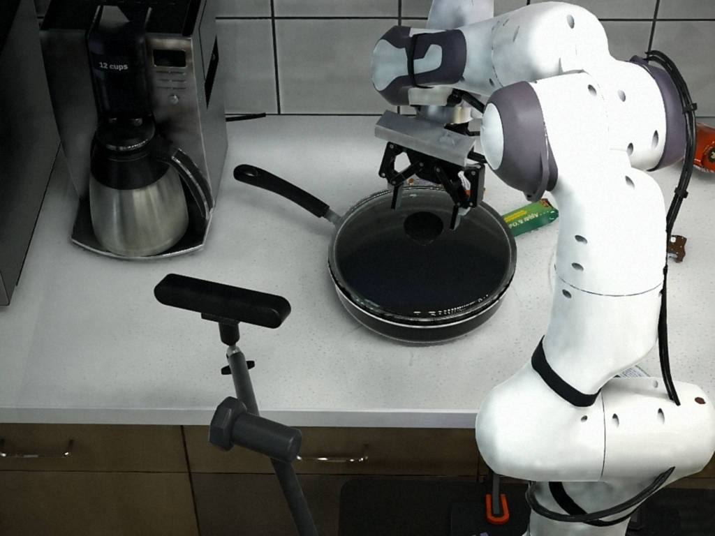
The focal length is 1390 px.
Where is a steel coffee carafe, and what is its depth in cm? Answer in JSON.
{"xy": [146, 184], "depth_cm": 203.8}
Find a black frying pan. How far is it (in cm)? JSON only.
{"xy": [403, 331], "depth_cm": 198.2}
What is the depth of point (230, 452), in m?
2.064
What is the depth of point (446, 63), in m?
1.578
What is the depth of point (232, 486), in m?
2.129
